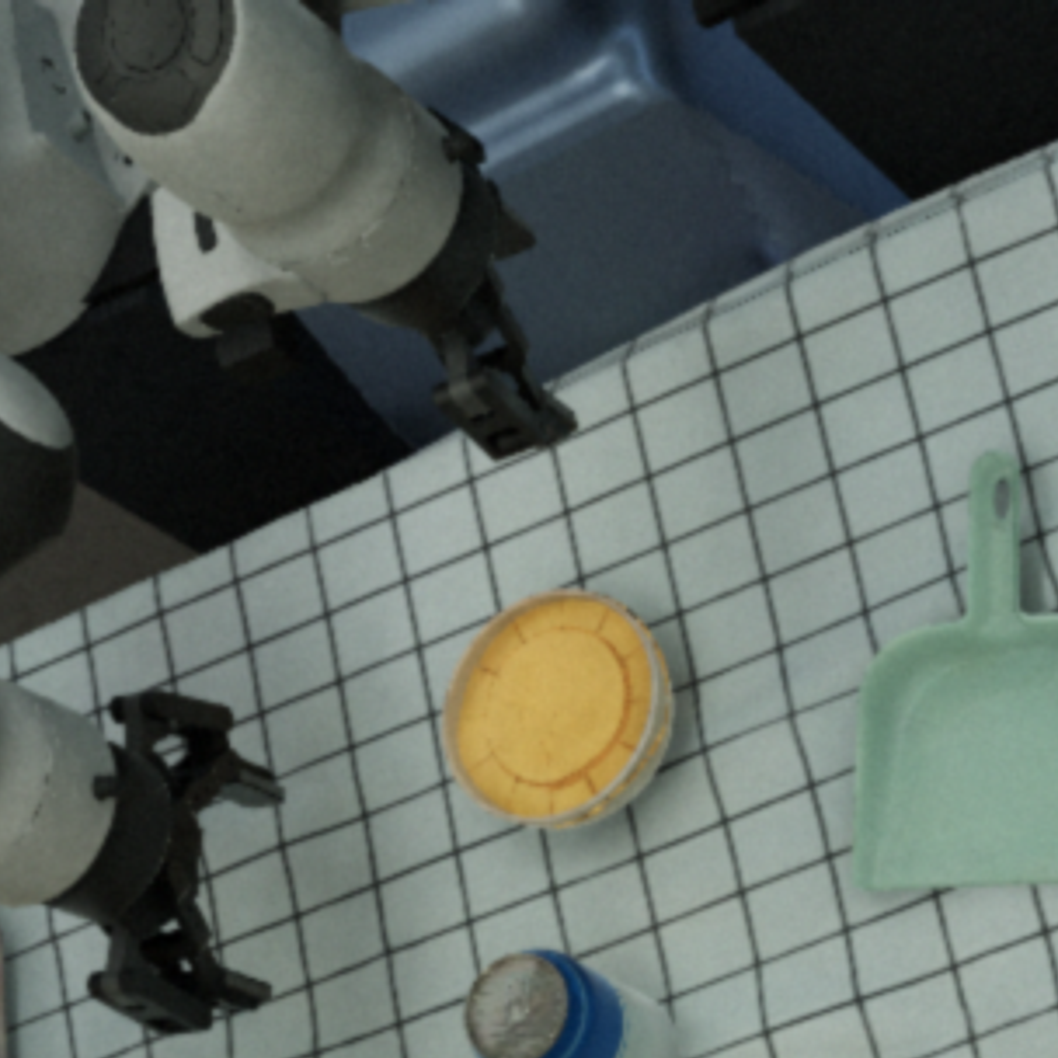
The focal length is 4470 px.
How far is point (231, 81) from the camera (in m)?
1.647
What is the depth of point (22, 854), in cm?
183.1
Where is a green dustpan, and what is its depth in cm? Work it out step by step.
Location: (962, 774)
Edges: (987, 452), (997, 887)
Apparent size = sqrt((997 - 987)**2 + (887 - 452)**2) = 435 px
Real size ~ 20.3 cm
Distance from the camera = focal length * real size / apparent size = 4470 * 20.3 / 435 = 208.6 cm
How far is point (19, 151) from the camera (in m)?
2.348
